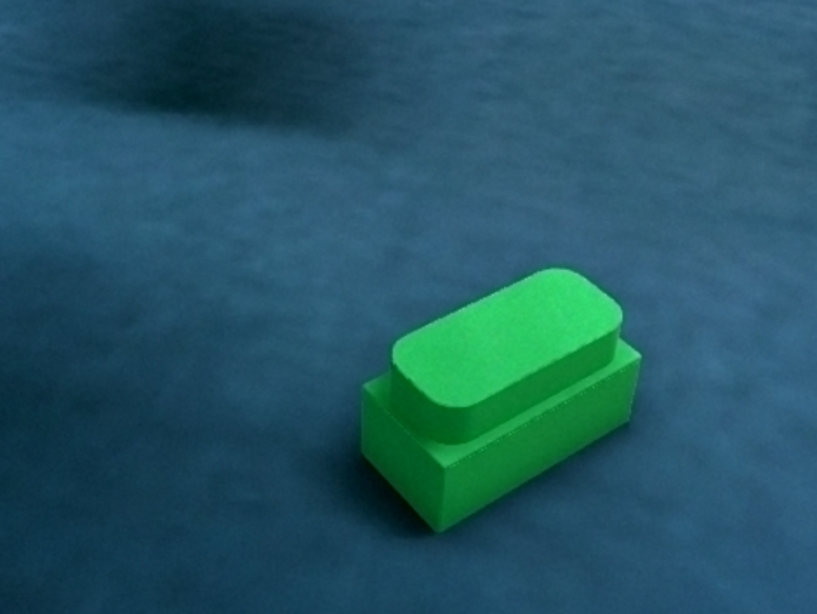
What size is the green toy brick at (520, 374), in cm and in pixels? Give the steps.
Physical size ~ 7.1 cm
Edges: (372, 464), (621, 315)
Apparent size = sqrt((621 - 372)**2 + (464 - 315)**2) = 290 px
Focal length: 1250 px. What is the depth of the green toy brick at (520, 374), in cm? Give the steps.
Distance from the camera = focal length * physical size / apparent size = 1250 * 7.1 / 290 = 30.6 cm
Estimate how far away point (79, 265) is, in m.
0.362
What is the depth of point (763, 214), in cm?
41.1
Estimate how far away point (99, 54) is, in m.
0.463
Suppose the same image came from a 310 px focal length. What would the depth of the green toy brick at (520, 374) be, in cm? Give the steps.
Distance from the camera = focal length * physical size / apparent size = 310 * 7.1 / 290 = 7.6 cm
